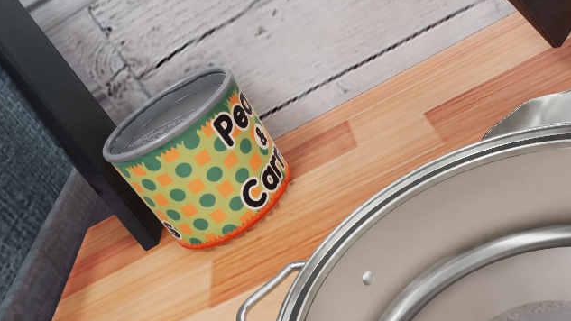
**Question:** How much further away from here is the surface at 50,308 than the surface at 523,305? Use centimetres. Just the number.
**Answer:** 15.8

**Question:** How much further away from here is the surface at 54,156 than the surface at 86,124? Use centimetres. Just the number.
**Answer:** 10.2

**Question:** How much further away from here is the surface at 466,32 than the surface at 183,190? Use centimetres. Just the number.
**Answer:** 5.4

